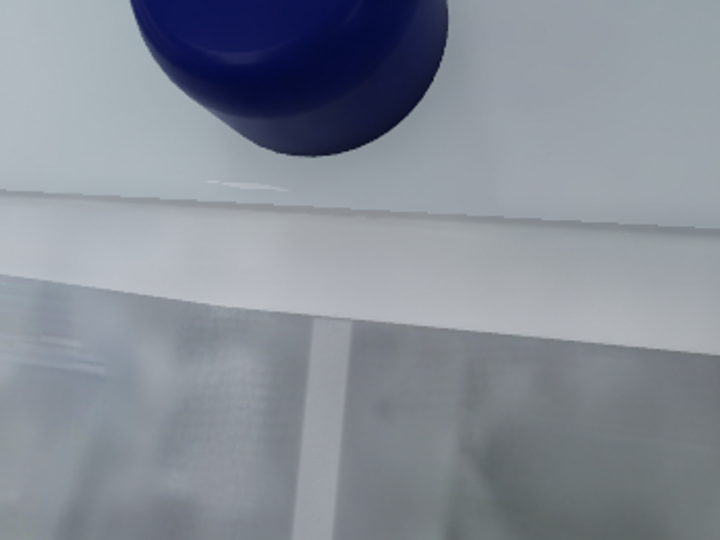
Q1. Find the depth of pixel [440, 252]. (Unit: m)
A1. 0.188 m

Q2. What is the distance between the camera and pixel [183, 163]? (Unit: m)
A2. 0.152 m

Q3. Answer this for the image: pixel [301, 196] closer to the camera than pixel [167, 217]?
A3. yes

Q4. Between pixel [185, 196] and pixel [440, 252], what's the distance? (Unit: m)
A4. 0.060 m

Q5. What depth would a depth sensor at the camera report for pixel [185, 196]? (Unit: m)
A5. 0.152 m

